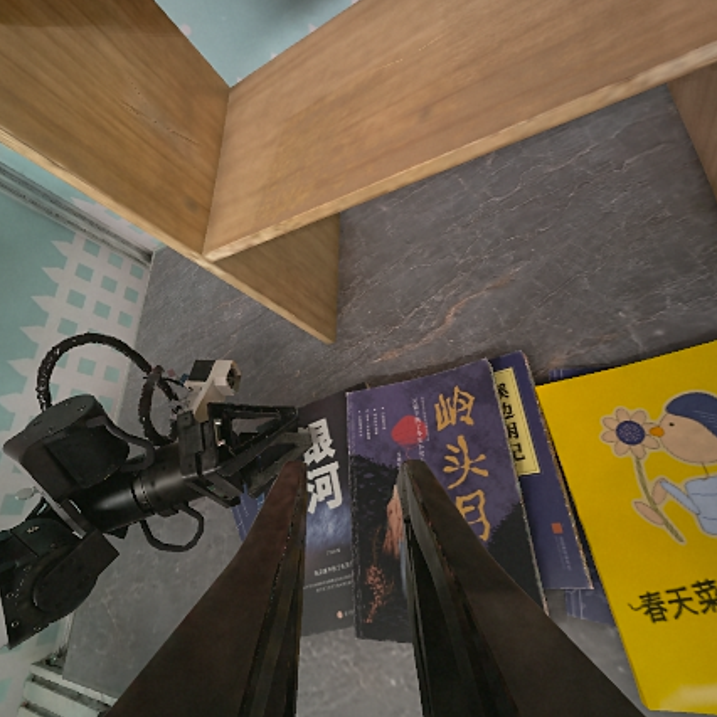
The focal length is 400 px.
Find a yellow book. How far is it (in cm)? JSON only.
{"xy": [704, 562], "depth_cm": 25.1}
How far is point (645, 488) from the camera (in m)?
0.279
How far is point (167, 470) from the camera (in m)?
0.356
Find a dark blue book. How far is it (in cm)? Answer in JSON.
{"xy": [551, 493], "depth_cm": 30.6}
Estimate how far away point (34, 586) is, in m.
0.296
